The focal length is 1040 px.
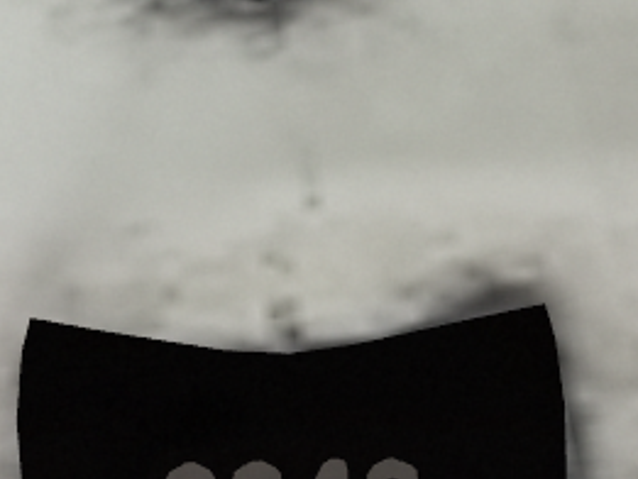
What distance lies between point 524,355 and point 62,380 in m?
0.046

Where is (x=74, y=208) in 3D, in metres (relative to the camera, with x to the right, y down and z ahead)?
(-0.027, -0.003, 0.112)

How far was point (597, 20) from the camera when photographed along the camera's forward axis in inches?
4.94

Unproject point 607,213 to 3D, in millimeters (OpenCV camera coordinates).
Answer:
(31, -3, 114)

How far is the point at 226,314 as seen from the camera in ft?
0.351

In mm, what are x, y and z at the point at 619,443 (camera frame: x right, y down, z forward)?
(29, 20, 102)

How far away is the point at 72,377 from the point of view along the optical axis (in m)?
0.100

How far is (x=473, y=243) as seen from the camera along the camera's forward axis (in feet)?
0.366

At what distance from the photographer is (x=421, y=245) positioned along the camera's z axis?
0.365 ft

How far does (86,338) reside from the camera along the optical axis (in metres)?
0.102

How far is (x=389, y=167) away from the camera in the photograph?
0.116 m

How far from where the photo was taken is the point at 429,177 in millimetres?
115

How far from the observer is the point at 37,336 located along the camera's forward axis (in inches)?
4.02
